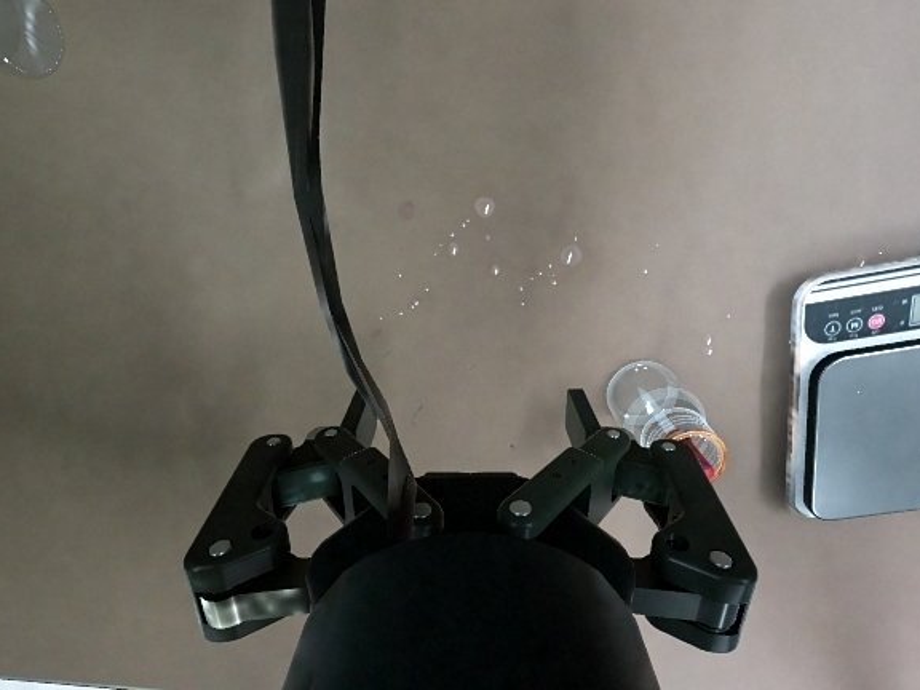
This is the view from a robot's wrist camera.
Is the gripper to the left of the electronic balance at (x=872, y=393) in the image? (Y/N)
Y
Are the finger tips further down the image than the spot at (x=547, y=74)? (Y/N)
Y.
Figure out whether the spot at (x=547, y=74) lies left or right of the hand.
For alignment with the spot at (x=547, y=74), the direction of travel is right.
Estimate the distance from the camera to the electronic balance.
From where the picture was taken, the electronic balance is about 33.4 centimeters away.
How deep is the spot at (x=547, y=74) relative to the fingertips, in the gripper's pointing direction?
Measured along the approach axis, the fingertips are short of the spot at (x=547, y=74) by 14.7 centimeters.
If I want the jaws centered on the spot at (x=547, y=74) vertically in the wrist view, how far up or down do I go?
The TCP, moving up or down in the tool frame to center on the spot at (x=547, y=74), needs to go 15.6 centimeters up.
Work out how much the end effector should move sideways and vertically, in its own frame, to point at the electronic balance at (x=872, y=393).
In the tool frame, pointing the fingers straight at the electronic balance at (x=872, y=393) calls for a shift of 28.7 centimeters right and 5.1 centimeters down.
